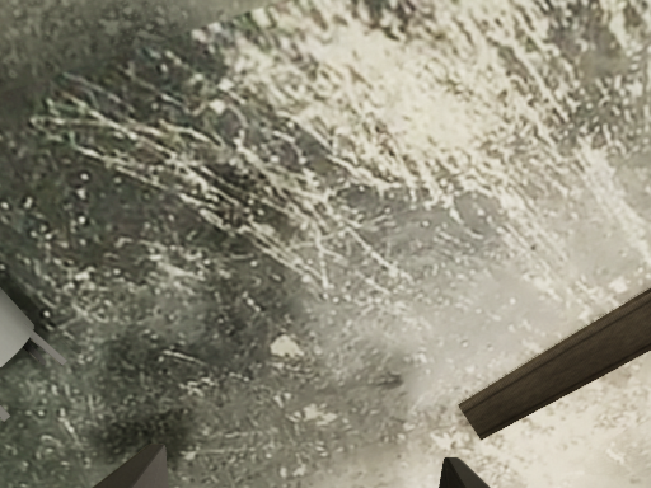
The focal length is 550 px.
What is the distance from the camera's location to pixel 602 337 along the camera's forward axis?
0.192 m

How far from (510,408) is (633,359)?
47 mm

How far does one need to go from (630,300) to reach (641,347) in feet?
0.061

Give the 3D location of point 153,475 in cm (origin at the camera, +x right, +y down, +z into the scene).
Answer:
(-3.0, 4.1, 9.6)

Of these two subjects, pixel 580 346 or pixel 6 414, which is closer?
pixel 6 414

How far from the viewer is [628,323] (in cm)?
19.1

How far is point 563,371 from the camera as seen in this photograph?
0.642ft

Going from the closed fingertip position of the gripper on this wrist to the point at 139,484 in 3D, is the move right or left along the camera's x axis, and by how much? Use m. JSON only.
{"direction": "left", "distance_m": 0.026}

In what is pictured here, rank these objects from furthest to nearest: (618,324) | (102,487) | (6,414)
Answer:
(618,324), (6,414), (102,487)

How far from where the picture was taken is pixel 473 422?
0.200 metres

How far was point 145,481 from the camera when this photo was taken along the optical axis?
3.59 inches

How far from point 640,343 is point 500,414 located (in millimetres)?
55

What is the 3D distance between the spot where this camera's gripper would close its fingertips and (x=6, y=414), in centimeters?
9.4

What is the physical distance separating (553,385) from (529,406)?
0.011 m

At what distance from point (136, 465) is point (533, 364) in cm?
14.7

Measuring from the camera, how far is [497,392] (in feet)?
0.644

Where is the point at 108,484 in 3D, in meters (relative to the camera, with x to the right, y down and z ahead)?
(-0.033, 0.037, 0.084)

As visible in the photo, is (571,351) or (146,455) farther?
(571,351)

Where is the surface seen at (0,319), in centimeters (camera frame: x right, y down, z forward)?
(-9.2, 2.1, 15.5)

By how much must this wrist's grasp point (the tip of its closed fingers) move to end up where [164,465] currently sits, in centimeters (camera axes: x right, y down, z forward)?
(-2.6, -0.3, -0.3)

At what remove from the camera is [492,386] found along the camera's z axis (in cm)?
19.6

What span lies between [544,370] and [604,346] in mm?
22

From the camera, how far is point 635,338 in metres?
0.193

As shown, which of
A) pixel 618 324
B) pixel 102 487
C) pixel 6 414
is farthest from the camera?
pixel 618 324

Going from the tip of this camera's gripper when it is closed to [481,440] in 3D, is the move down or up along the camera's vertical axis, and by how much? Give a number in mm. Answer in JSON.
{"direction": "down", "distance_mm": 28}

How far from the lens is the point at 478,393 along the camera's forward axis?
7.79 inches

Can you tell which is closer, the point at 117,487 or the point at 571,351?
the point at 117,487
